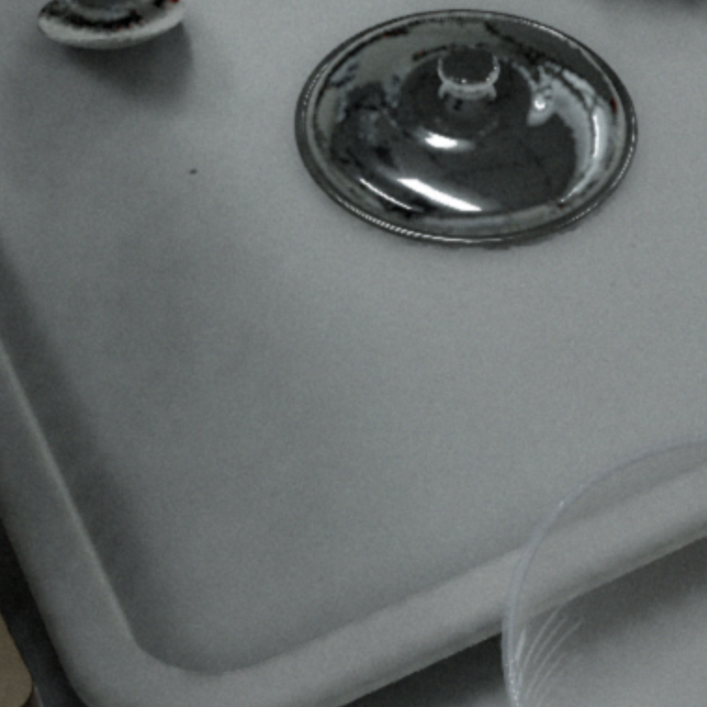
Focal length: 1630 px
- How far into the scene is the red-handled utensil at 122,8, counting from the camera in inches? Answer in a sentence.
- The z-distance from the camera to the red-handled utensil at 122,8 is 18.7 inches.
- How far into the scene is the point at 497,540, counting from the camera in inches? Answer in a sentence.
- The z-distance from the camera to the point at 497,540 is 14.2 inches.
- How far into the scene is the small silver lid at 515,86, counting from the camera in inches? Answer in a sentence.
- The z-distance from the camera to the small silver lid at 515,86 is 17.2 inches.
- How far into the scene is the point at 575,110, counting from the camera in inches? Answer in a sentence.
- The z-distance from the camera to the point at 575,110 is 17.0 inches.
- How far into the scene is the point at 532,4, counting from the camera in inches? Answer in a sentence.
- The z-distance from the camera to the point at 532,4 is 18.7 inches.
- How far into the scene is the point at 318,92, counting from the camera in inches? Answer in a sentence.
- The z-distance from the camera to the point at 318,92 is 17.5 inches.
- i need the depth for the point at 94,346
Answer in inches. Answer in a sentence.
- The point at 94,346 appears at a camera distance of 15.6 inches.
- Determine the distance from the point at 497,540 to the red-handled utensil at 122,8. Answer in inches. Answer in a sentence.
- Between the point at 497,540 and the red-handled utensil at 122,8, the distance is 8.1 inches.
